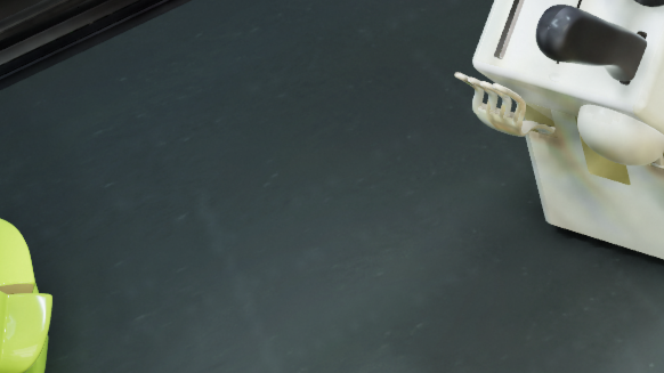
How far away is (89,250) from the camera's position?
1.185 meters

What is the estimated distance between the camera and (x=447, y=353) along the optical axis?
3.608ft

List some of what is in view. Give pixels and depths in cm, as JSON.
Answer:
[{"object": "toy fork", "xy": [482, 110], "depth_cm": 106.6}, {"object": "toy spoon", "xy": [608, 140], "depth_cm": 102.3}, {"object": "toy knife", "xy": [591, 38], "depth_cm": 98.8}]

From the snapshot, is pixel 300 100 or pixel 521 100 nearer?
pixel 521 100

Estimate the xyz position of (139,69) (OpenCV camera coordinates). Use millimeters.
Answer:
(-80, -49, 1260)

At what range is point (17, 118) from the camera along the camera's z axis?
125.4 centimetres

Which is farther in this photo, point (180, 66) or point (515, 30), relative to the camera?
point (180, 66)

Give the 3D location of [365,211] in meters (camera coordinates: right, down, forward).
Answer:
(0.013, 0.010, 1.165)

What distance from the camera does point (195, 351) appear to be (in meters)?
1.130

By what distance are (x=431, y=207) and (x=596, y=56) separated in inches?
7.04

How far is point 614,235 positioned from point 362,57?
170mm

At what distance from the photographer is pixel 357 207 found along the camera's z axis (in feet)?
3.831

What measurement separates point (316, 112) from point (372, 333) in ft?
0.431

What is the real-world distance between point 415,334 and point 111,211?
0.154 m

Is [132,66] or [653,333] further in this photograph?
[132,66]

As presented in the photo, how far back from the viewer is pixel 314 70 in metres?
1.234

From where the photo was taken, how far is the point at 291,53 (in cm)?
124.5

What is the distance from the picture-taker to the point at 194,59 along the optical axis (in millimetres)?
1256
